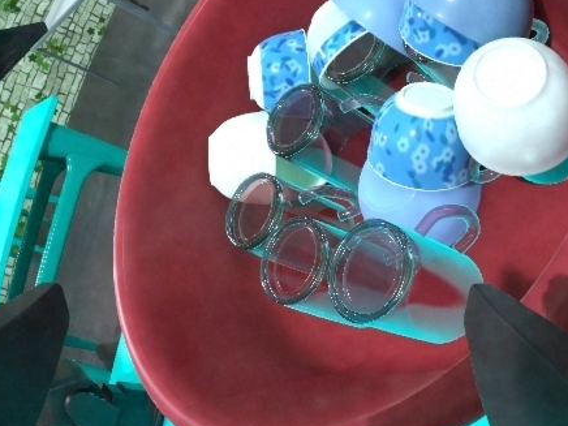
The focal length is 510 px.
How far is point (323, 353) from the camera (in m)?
0.385
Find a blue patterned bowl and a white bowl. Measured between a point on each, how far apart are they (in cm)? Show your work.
Blue patterned bowl: at (430, 143), depth ≈ 30.2 cm
White bowl: at (542, 103), depth ≈ 23.3 cm
Offset in the image plane ≈ 4.5 cm
Depth offset = 30.2 − 23.3 = 6.9 cm
Straight-line distance = √(offset in the image plane² + depth offset²) = √(4.5² + 6.9²) = 8.2 cm
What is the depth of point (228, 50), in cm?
43.9
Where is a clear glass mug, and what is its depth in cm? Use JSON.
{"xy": [401, 295], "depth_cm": 26.4}
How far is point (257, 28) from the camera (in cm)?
43.3
